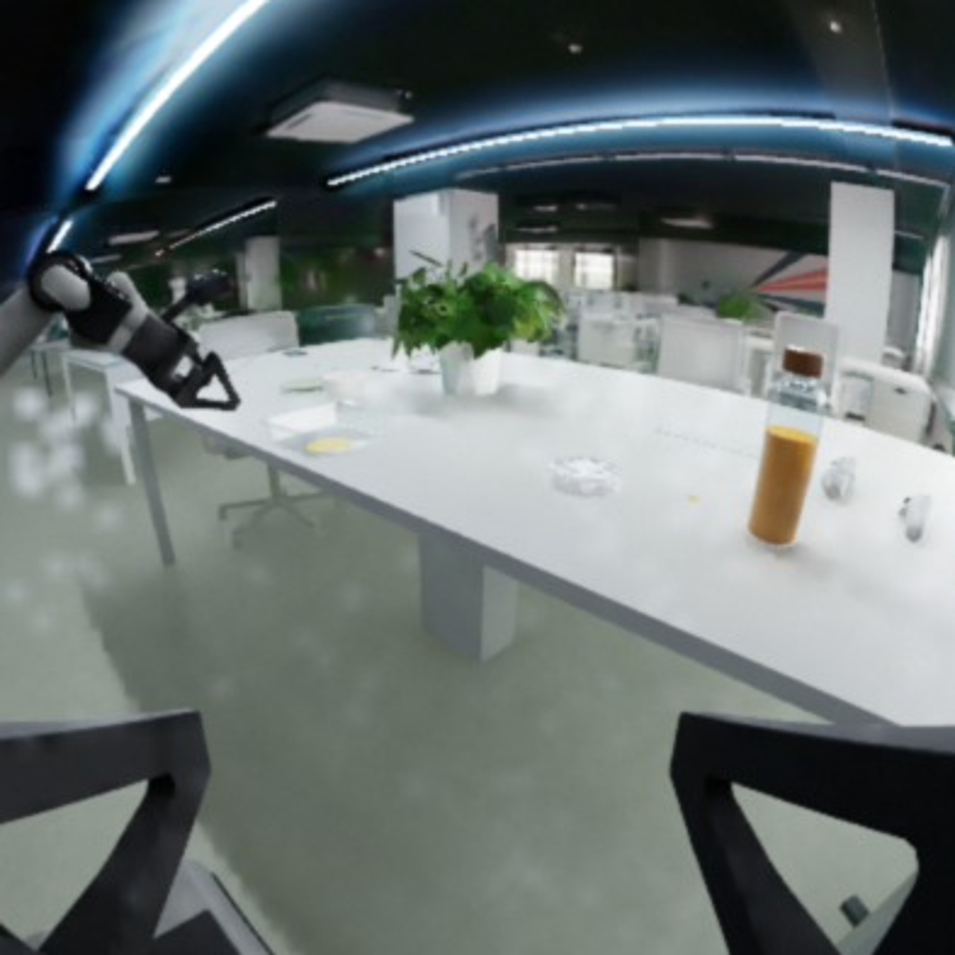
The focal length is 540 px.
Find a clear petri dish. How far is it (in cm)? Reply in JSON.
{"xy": [596, 472], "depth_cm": 69.6}
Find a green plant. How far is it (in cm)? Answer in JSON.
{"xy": [470, 324], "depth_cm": 101.9}
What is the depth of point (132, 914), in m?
0.058
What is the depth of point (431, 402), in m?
1.171
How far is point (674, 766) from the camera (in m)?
0.091
